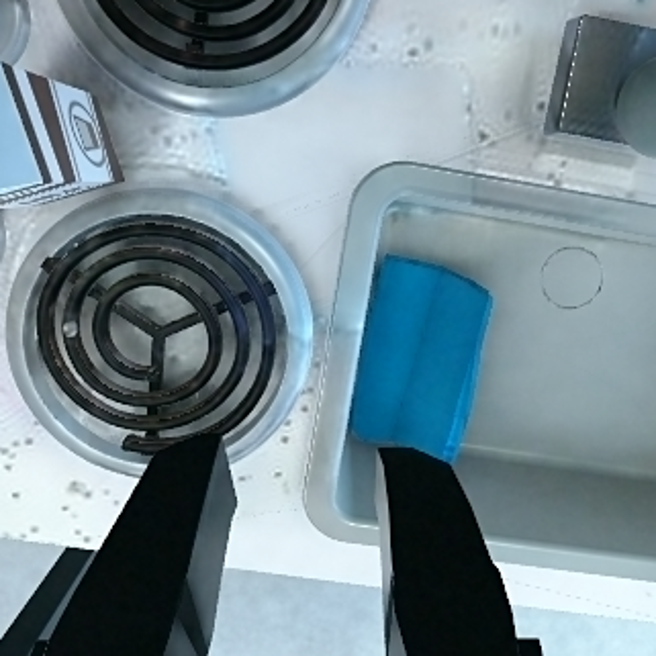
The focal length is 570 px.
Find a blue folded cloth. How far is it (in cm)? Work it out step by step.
Pixel: (411, 346)
Opposite edges: (364, 347), (477, 370)
Apparent size = √((477 − 364)² + (370 − 347)²) = 115 px
True size ≈ 6.5 cm
Distance from the camera = focal length × true size / apparent size = 570 × 6.5 / 115 = 32.2 cm
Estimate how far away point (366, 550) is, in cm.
28.3
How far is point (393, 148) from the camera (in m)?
0.255
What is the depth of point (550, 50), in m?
0.252
